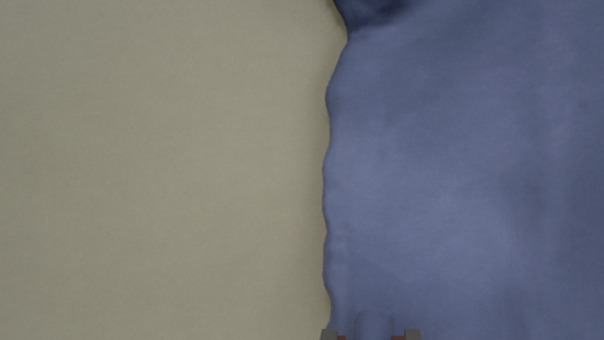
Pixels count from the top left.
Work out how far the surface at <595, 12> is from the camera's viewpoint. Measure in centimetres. ~18.2 centimetres
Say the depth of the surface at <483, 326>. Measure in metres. ~0.168 metres
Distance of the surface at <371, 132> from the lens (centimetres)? ~18.7 centimetres
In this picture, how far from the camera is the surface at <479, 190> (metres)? ~0.178 metres
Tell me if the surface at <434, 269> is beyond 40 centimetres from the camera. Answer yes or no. No
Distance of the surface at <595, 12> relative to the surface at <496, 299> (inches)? ~3.3 inches
